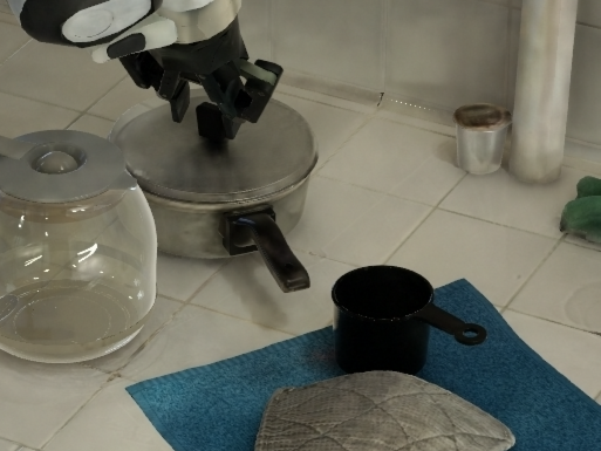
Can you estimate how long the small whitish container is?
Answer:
0.06 m.
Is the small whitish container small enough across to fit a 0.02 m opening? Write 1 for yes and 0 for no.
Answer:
0
